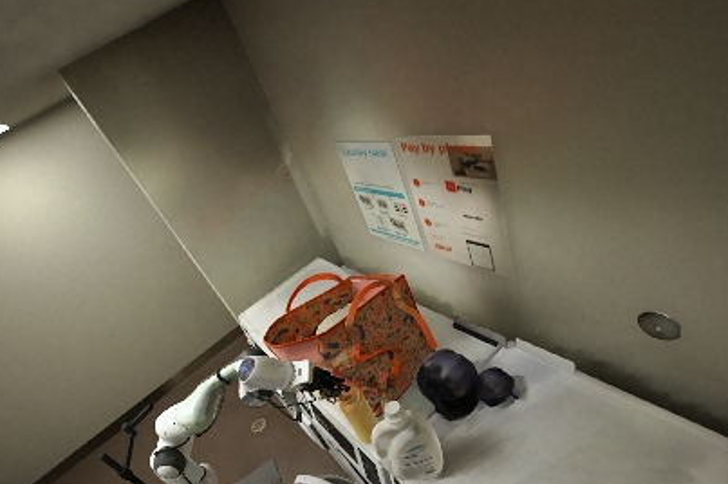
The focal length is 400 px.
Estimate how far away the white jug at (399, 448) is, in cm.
121.9
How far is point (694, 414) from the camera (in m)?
1.243
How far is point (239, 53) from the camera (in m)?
2.064
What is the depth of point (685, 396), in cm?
122.8
